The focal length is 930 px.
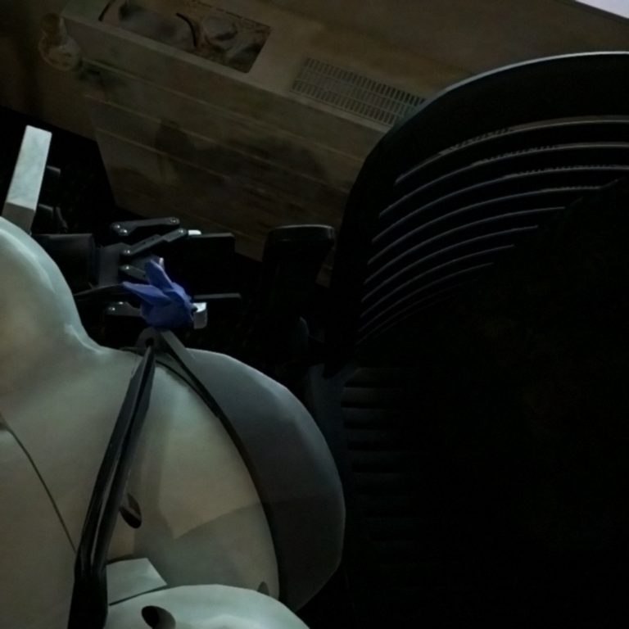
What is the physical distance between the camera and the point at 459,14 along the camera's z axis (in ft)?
3.36

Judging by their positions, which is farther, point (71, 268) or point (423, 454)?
point (423, 454)

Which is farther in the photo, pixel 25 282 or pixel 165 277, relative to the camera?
pixel 165 277

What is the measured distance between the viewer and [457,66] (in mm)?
1098

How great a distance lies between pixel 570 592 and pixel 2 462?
89.3 cm

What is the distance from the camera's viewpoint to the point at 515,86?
756mm

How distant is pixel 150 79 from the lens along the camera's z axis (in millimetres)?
1148

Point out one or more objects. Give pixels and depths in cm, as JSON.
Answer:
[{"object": "black office chair", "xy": [388, 282], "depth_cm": 86.0}]

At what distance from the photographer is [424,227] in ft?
2.72

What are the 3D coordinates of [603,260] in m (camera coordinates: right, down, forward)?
(0.251, -0.047, 0.805)

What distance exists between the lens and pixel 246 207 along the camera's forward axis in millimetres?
1342

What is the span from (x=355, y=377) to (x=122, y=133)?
0.50 meters

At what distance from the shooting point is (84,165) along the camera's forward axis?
67.03 inches

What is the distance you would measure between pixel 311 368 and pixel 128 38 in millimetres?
447

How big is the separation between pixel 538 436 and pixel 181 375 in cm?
69.9

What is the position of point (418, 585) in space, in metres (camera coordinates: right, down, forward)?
(0.143, 0.374, 1.277)

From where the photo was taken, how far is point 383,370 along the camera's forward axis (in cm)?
110.7

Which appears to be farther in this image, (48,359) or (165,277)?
(165,277)
